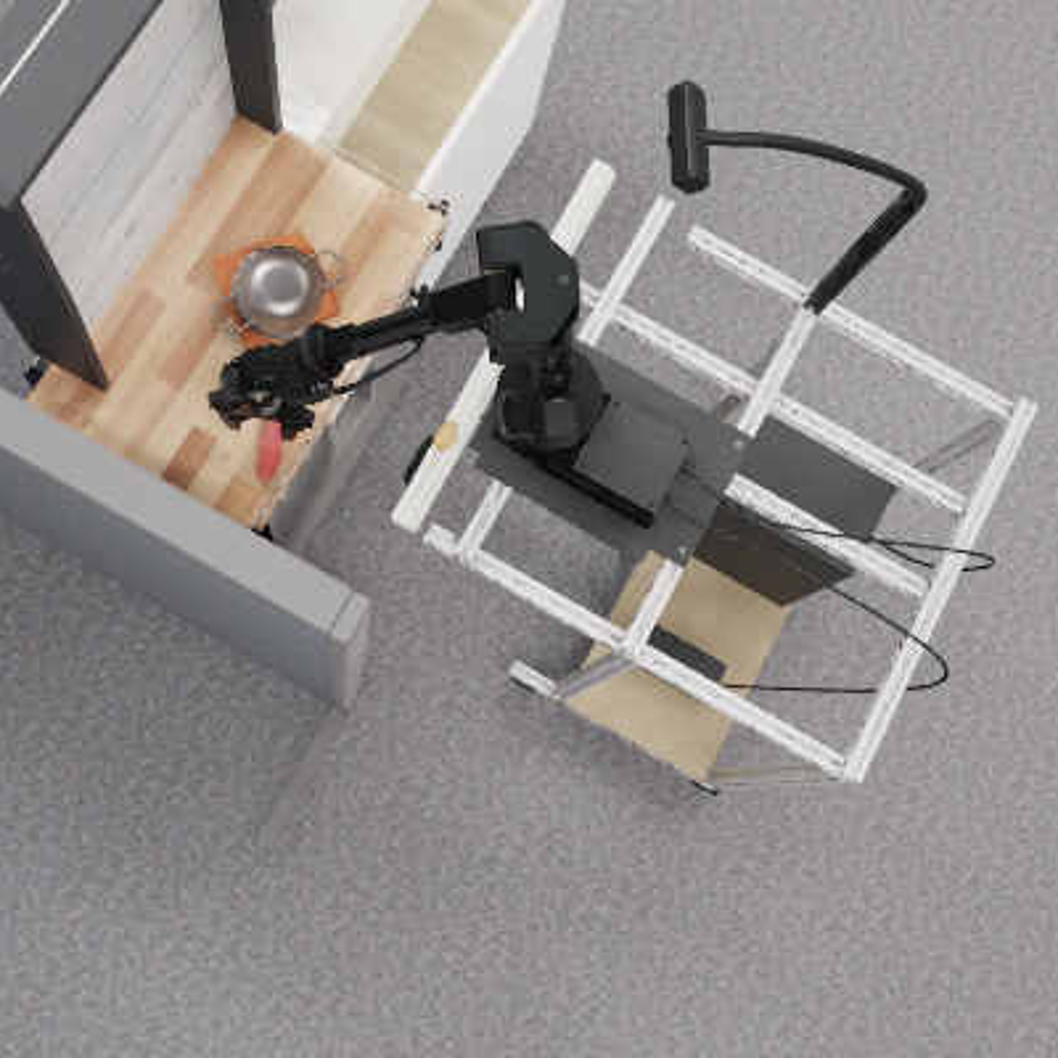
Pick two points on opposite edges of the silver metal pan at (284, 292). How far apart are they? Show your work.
True span ≈ 9.4 cm
Opposite edges: (276, 338), (283, 246)
Span in pixels = sqrt((283 - 276)^2 + (338 - 246)^2) = 92 px
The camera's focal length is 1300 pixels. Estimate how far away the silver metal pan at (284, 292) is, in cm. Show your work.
Distance from the camera = focal length * true span / span in pixels = 1300 * 9.4 / 92 = 132.8 cm
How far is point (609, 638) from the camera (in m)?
1.331
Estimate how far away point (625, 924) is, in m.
1.844
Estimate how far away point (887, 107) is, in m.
2.157
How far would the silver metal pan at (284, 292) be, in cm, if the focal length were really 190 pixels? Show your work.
Distance from the camera = focal length * true span / span in pixels = 190 * 9.4 / 92 = 19.4 cm
